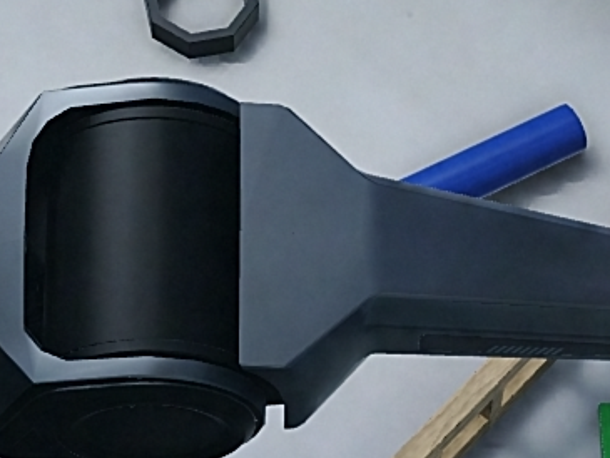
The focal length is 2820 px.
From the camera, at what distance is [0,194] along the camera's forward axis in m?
0.774

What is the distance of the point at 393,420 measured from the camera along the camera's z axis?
118.3 cm

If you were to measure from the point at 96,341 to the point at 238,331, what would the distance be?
0.129ft

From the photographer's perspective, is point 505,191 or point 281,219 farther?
point 505,191

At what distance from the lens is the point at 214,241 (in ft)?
2.505

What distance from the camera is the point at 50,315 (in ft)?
2.512

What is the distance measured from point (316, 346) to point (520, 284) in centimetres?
6.3

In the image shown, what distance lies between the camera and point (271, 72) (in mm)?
1261

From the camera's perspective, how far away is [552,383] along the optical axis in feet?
3.914

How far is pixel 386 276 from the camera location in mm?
763

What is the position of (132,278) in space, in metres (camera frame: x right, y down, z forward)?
(-0.046, 0.013, 0.752)

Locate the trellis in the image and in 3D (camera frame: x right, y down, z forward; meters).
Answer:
[520,373], at (0.090, 0.060, 1.180)

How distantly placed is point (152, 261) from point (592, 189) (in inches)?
20.13

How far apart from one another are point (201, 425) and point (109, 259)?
0.051 m

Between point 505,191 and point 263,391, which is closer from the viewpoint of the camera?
point 263,391

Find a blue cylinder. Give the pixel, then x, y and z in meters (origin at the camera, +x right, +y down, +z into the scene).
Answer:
(477, 171), at (0.074, -0.025, 1.215)

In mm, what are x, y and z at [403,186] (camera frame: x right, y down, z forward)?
(27, -12, 779)

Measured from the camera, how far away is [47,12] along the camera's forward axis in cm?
127.3

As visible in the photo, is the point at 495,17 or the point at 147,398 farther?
the point at 495,17
